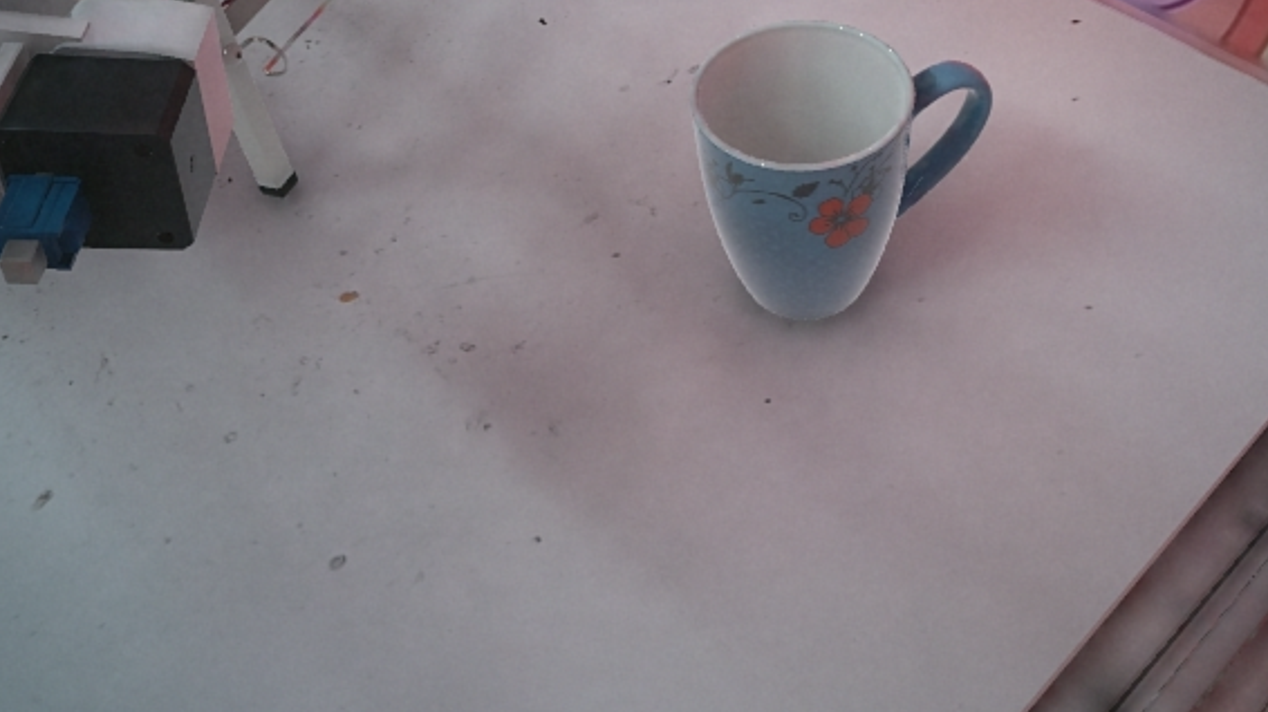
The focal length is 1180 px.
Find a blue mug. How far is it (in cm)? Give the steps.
Pixel: (782, 218)
Edges: (726, 250), (884, 42)
Size in pixels = sqrt((884 - 726)^2 + (250 - 42)^2) = 261 px
Real size ≈ 9.8 cm
Distance = focal length * real size / size in pixels = 1180 * 9.8 / 261 = 44.3 cm
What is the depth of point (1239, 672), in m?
0.436
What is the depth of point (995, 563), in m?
0.412
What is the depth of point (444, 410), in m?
0.466
